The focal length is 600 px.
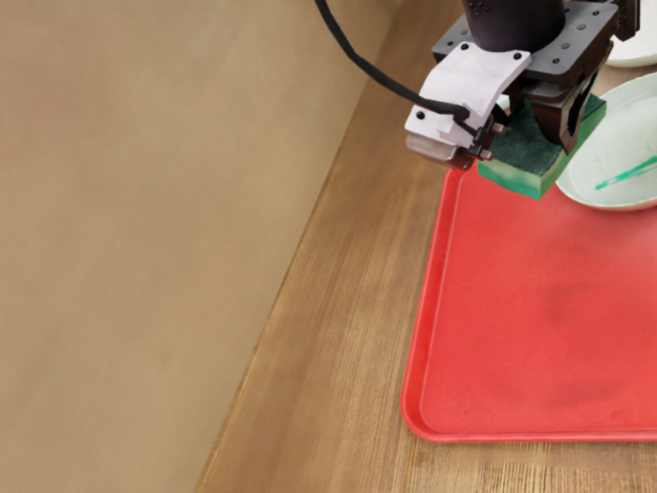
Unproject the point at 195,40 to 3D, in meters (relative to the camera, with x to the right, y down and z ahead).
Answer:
(-0.176, -0.272, 0.792)

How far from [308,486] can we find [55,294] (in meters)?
0.309

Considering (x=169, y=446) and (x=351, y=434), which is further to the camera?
(x=169, y=446)

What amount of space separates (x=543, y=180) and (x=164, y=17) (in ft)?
1.788

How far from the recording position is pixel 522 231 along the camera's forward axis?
0.660 metres

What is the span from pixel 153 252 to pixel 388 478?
352mm

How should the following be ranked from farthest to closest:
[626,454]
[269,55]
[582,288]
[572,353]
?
[269,55] → [582,288] → [572,353] → [626,454]

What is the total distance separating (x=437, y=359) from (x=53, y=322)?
376 millimetres

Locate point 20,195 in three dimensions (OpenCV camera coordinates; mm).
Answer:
(-291, -48, 565)

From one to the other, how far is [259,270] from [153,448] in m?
0.272

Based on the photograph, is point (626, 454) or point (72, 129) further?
point (72, 129)

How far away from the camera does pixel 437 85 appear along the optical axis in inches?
15.03

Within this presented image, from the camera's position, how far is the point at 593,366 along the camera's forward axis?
0.509 metres

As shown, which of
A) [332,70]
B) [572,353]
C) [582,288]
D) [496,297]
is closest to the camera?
[572,353]

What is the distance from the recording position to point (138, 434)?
2.044ft

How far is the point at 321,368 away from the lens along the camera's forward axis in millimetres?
688

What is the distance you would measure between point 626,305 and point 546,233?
0.429 feet

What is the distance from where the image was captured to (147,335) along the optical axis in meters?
0.653

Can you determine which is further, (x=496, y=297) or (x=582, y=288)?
(x=496, y=297)

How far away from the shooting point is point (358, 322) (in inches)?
27.82

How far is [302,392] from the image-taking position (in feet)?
2.226

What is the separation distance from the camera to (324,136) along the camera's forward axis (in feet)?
3.288

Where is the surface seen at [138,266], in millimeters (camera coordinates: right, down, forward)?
(-209, 22, 659)
